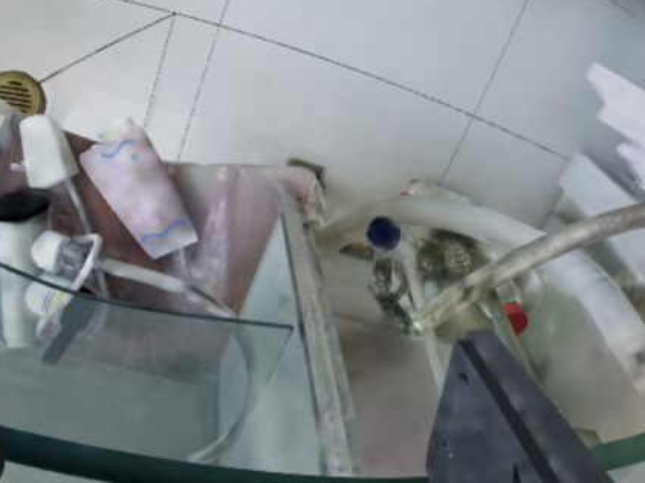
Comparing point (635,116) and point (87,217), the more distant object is point (635,116).
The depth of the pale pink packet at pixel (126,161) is 19 inches.
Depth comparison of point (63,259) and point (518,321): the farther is point (518,321).
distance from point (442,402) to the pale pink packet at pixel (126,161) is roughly 18 inches
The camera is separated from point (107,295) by 23 inches.
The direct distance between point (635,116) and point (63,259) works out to 25 inches.
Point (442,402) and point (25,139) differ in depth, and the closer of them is point (442,402).
